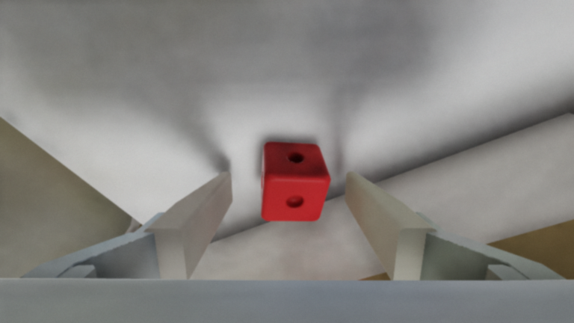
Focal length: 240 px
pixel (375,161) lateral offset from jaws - right 5.6 cm
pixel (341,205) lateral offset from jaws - right 3.7 cm
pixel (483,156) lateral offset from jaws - right 12.0 cm
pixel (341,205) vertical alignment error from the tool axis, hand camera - down 2.1 cm
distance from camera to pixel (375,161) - 15.7 cm
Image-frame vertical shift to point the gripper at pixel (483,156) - up
